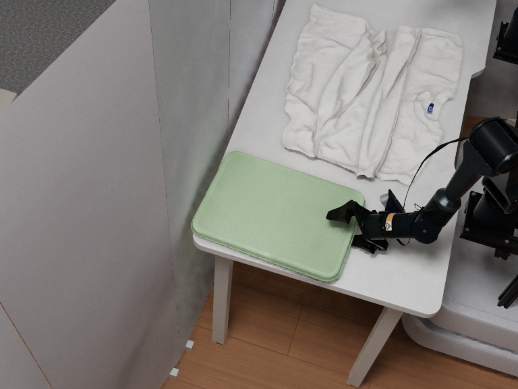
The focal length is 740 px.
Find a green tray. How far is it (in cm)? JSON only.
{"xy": [243, 187], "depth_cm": 179.3}
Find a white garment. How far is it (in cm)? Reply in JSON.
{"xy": [356, 114], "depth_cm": 195.2}
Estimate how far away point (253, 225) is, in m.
1.736
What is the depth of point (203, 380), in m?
2.320
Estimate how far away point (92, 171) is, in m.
1.124
